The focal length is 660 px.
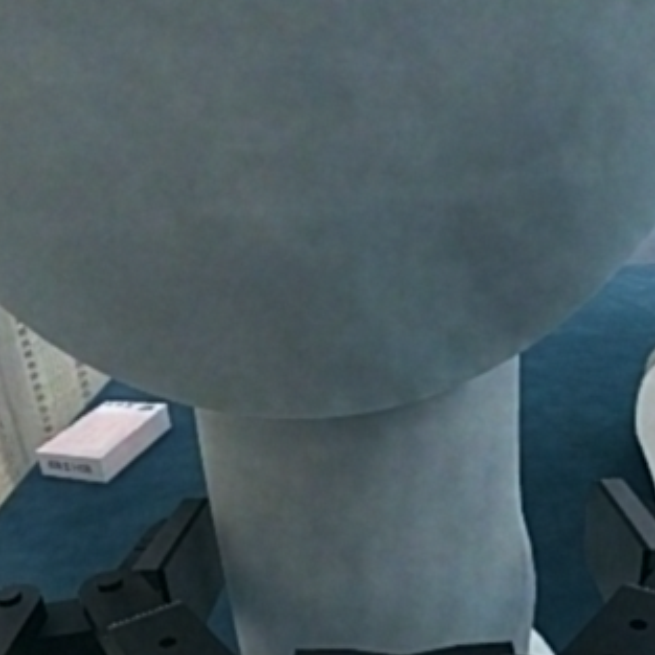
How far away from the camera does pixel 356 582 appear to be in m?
0.109

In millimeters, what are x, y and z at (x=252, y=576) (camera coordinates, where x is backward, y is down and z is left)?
(-120, 48, 15)

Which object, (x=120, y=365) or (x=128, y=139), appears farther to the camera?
(x=120, y=365)

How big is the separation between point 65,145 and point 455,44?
24 millimetres

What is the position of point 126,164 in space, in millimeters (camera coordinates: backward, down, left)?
(-38, -10, 12)

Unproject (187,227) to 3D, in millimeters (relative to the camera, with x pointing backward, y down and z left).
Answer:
(-42, -7, 9)

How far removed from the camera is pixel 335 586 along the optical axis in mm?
110

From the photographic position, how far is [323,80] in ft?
0.116

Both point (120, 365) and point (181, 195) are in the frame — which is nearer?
point (181, 195)

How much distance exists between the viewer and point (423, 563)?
110 millimetres

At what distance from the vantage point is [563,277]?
57 mm

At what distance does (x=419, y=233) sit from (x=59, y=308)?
0.030 meters

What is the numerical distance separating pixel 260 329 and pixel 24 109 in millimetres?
24

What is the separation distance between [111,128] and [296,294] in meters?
0.018

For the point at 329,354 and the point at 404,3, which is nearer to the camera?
the point at 404,3

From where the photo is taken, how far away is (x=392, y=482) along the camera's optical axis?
0.351 feet

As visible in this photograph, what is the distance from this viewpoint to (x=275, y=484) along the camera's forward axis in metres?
0.111

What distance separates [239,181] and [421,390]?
3.8 cm

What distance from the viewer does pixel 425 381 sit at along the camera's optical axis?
0.066 m

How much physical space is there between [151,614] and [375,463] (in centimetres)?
4.4

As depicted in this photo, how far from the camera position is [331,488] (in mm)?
108
